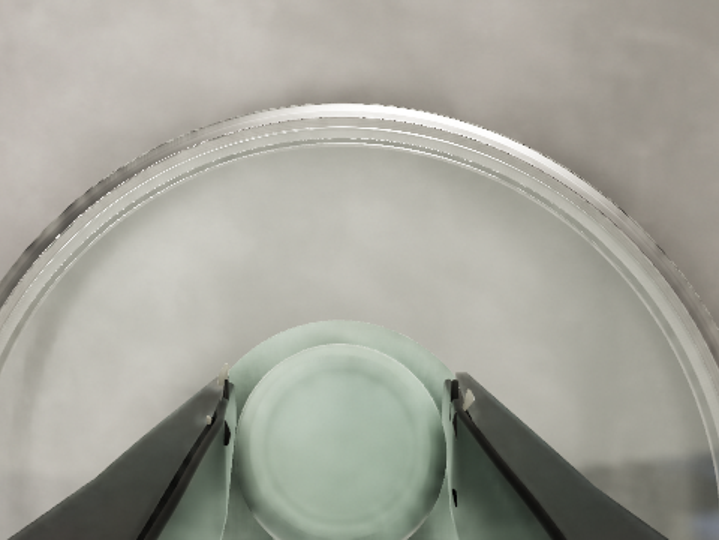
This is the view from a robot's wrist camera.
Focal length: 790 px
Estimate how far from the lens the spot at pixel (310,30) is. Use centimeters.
21.3 cm.

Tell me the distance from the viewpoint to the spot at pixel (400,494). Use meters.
0.106 m.

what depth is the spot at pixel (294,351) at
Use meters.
0.138 m.

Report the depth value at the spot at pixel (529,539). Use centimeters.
8.6 cm.

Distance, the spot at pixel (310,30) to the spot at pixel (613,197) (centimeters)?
9.0 cm.

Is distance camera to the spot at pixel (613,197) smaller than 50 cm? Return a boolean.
True

